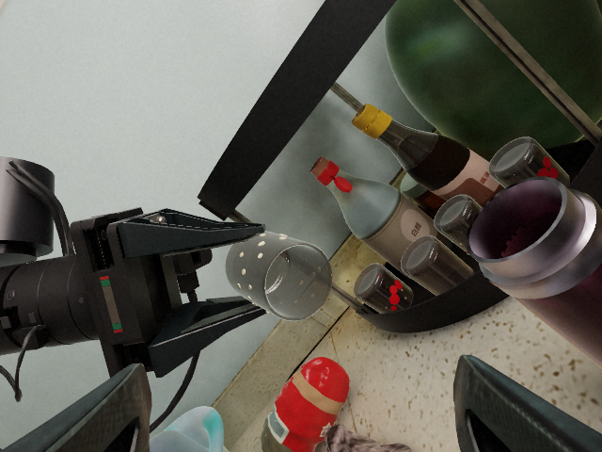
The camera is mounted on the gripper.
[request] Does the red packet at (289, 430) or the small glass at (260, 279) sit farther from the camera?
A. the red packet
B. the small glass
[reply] A
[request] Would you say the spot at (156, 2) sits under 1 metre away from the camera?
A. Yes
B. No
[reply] A
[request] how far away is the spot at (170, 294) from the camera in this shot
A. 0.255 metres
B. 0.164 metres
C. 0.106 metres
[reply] A
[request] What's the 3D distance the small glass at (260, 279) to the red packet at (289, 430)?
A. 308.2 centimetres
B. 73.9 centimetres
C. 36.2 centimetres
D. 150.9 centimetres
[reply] C
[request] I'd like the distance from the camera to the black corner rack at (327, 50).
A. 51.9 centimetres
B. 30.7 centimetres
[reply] B
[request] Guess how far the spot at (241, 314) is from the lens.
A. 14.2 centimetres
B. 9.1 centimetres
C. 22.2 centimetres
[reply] C
